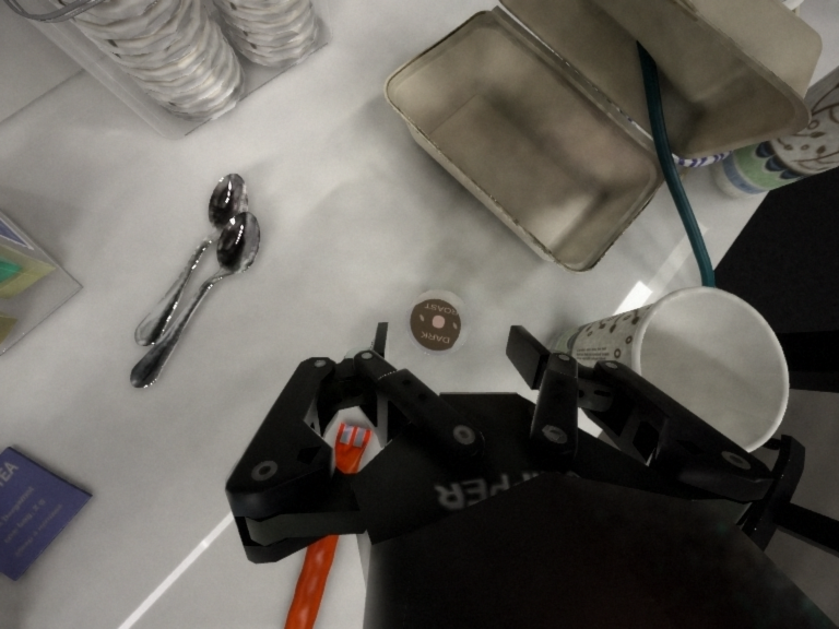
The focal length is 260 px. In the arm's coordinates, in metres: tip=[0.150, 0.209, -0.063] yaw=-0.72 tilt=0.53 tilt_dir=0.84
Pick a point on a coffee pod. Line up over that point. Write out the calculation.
Coffee pod: at (447, 332)
Where the gripper would land: (439, 334)
Gap right in the picture ≈ 0.005 m
Gap up in the picture ≈ 0.002 m
Picture right, in the arm's axes = (cos(yaw), sin(yaw)) = (cos(-0.72), sin(-0.72)) = (0.752, -0.659)
Picture up, in the arm's axes = (-sin(yaw), cos(yaw)) = (0.659, 0.752)
Move = gap right × picture right + gap up × picture up = 0.005 × (0.752, -0.659) + 0.002 × (0.659, 0.752) = (0.005, -0.002) m
Target = tip + move = (0.150, 0.209) + (0.005, -0.002) = (0.155, 0.207) m
Distance to move = √(0.005² + (-0.002)²) = 0.005 m
Lined up before moving (within 0.02 m)? 0.005 < 0.02, so yes
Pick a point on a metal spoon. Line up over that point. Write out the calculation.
Metal spoon: at (150, 329)
Where the gripper would land: (439, 334)
Gap right in the picture ≈ -0.239 m
Gap up in the picture ≈ 0.004 m
Picture right, in the arm's axes = (cos(yaw), sin(yaw)) = (cos(-0.72), sin(-0.72)) = (0.752, -0.659)
Picture up, in the arm's axes = (-sin(yaw), cos(yaw)) = (0.659, 0.752)
Move = gap right × picture right + gap up × picture up = -0.239 × (0.752, -0.659) + 0.004 × (0.659, 0.752) = (-0.177, 0.161) m
Target = tip + move = (0.150, 0.209) + (-0.177, 0.161) = (-0.027, 0.370) m
Distance to move = √((-0.177)² + 0.161²) = 0.239 m
Lined up before moving (within 0.02 m)? 0.239 ≥ 0.02, so no
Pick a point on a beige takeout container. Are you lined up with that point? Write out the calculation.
Beige takeout container: at (543, 176)
Where the gripper would land: (439, 334)
Gap right in the picture ≈ 0.117 m
Gap up in the picture ≈ 0.169 m
Picture right, in the arm's axes = (cos(yaw), sin(yaw)) = (cos(-0.72), sin(-0.72)) = (0.752, -0.659)
Picture up, in the arm's axes = (-sin(yaw), cos(yaw)) = (0.659, 0.752)
Move = gap right × picture right + gap up × picture up = 0.117 × (0.752, -0.659) + 0.169 × (0.659, 0.752) = (0.199, 0.050) m
Target = tip + move = (0.150, 0.209) + (0.199, 0.050) = (0.349, 0.259) m
Distance to move = √(0.199² + 0.050²) = 0.205 m
Lined up (within 0.02 m)? 0.205 ≥ 0.02, so no
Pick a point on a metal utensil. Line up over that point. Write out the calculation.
Metal utensil: at (246, 237)
Where the gripper would land: (439, 334)
Gap right in the picture ≈ -0.168 m
Gap up in the picture ≈ 0.087 m
Picture right, in the arm's axes = (cos(yaw), sin(yaw)) = (cos(-0.72), sin(-0.72)) = (0.752, -0.659)
Picture up, in the arm's axes = (-sin(yaw), cos(yaw)) = (0.659, 0.752)
Move = gap right × picture right + gap up × picture up = -0.168 × (0.752, -0.659) + 0.087 × (0.659, 0.752) = (-0.069, 0.176) m
Target = tip + move = (0.150, 0.209) + (-0.069, 0.176) = (0.081, 0.385) m
Distance to move = √((-0.069)² + 0.176²) = 0.189 m
Lined up before moving (within 0.02 m)? 0.189 ≥ 0.02, so no
